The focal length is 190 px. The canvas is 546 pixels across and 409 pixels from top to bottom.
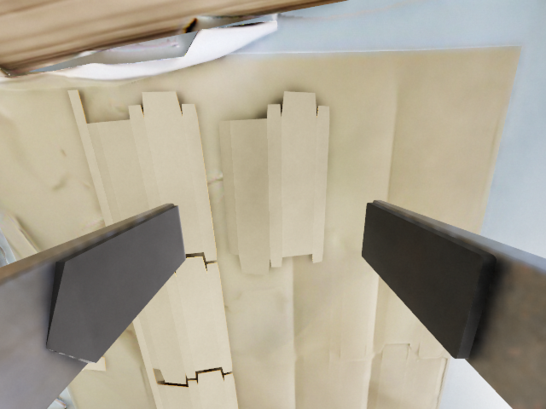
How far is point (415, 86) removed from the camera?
137 millimetres

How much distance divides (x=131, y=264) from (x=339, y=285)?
0.17 meters

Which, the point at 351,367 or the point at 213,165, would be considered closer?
the point at 213,165

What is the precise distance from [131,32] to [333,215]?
0.620ft

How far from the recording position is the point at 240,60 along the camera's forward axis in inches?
5.31

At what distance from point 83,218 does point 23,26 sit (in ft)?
0.41

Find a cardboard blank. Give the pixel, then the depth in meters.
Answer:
[264, 164], 0.140 meters

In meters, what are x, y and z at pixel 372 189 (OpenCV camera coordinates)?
(0.082, -0.012, 0.154)

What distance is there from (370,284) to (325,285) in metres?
0.04

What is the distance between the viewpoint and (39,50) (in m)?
0.12

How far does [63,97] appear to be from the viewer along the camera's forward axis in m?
0.14

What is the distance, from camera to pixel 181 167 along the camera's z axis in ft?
0.48

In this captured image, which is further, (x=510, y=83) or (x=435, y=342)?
(x=435, y=342)

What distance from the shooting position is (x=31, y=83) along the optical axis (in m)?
0.14

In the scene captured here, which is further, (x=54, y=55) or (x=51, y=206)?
(x=51, y=206)

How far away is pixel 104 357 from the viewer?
195 millimetres

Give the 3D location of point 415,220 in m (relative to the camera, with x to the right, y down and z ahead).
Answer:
(0.048, 0.005, 0.062)

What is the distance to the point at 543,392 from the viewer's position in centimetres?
3.3
